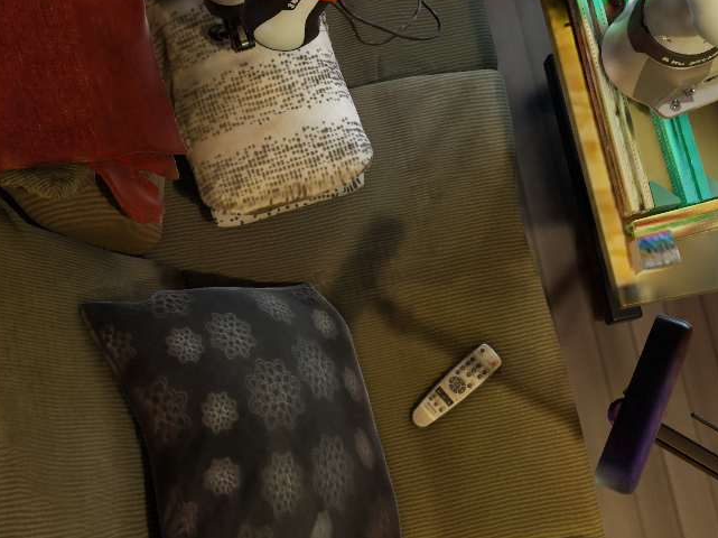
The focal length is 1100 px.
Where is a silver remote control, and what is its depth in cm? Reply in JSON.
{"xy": [444, 395], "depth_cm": 170.8}
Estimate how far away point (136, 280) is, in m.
1.597
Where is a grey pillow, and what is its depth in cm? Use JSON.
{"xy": [285, 369], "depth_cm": 151.3}
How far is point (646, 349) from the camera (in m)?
1.038
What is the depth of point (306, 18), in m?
1.325
